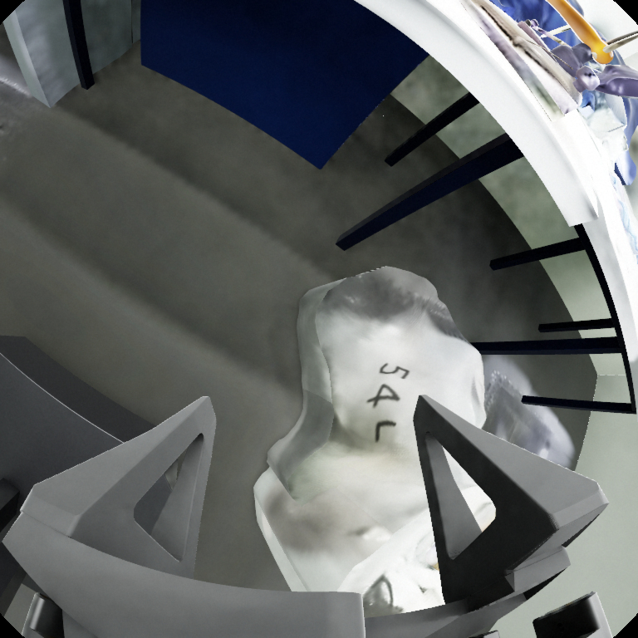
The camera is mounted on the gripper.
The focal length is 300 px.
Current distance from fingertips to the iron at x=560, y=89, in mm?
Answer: About 414 millimetres.
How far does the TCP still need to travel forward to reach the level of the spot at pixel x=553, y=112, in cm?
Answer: About 21.3 centimetres.
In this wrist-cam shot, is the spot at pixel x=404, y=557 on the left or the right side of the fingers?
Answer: My answer: right.
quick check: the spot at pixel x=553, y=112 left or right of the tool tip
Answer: For the spot at pixel x=553, y=112, it's right.
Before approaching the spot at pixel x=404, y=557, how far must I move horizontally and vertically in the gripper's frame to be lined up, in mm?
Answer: You'd move 140 millimetres to the right and 418 millimetres down.
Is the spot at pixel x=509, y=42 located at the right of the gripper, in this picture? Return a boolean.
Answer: True
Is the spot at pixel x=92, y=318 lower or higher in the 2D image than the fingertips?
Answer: The spot at pixel x=92, y=318 is higher in the 2D image.
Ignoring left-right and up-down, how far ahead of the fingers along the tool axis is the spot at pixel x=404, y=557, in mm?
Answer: I'd say 62 millimetres.
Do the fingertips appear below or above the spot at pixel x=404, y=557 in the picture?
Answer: In the picture, the fingertips are above the spot at pixel x=404, y=557.
